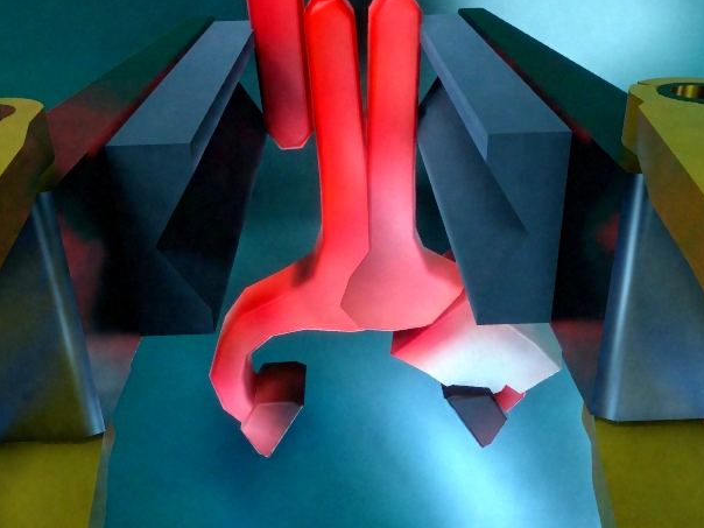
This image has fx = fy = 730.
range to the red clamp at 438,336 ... 14 centimetres
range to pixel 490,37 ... 10 centimetres
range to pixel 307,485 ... 22 centimetres
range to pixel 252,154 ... 11 centimetres
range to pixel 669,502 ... 5 centimetres
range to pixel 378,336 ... 20 centimetres
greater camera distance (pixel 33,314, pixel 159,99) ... pixel 159,99
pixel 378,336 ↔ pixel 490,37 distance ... 11 centimetres
